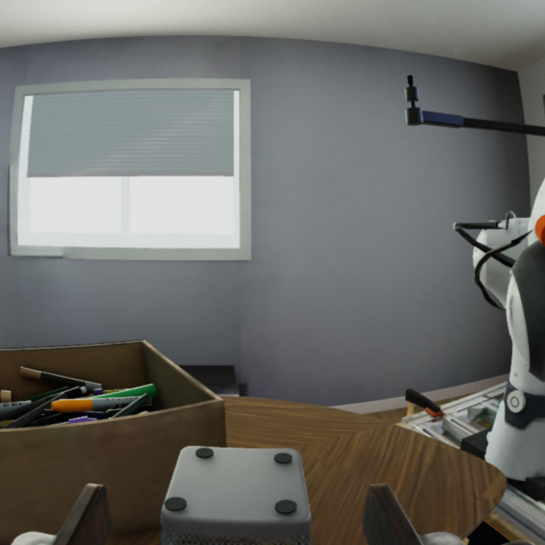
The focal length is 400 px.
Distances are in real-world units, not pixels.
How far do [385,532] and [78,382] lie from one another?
1.272ft

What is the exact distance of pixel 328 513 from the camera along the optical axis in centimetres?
30.3

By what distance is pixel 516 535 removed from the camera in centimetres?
43.9

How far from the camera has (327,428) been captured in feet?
1.508

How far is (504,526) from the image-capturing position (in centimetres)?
46.5

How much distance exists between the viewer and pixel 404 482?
33.9 cm

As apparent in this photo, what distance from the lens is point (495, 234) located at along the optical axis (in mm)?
509

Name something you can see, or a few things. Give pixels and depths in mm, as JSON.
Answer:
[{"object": "gray bin", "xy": [225, 501], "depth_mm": 174}]

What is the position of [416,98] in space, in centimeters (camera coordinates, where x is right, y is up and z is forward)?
(34.2, 38.7, 83.0)

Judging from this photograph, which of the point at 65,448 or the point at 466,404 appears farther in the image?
the point at 466,404

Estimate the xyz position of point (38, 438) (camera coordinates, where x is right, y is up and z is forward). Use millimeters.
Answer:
(-150, -117, 224)

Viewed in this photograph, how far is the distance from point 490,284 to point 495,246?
0.056 metres

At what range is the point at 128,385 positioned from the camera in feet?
1.455

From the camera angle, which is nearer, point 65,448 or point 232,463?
point 232,463

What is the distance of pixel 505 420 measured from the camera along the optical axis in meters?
0.535

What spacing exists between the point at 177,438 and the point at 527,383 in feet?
1.604

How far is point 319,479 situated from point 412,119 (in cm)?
77.0

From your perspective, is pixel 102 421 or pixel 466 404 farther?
pixel 466 404
